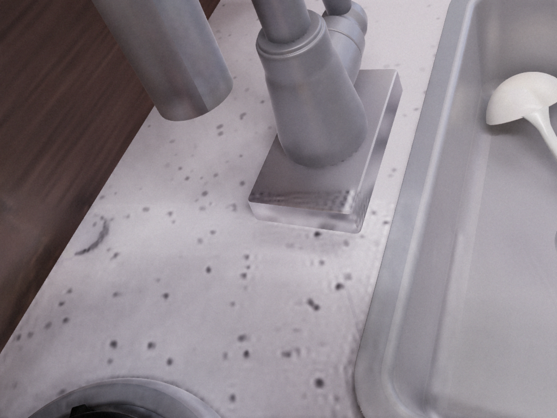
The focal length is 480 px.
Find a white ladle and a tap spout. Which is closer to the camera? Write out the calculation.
White ladle: pixel (513, 99), depth ≈ 27.5 cm
Tap spout: pixel (169, 36), depth ≈ 9.0 cm
Compare the depths: 9.0 < 27.5
Closer to the camera: tap spout
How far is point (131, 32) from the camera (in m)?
0.09
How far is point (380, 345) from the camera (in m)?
0.18
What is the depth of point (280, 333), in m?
0.20
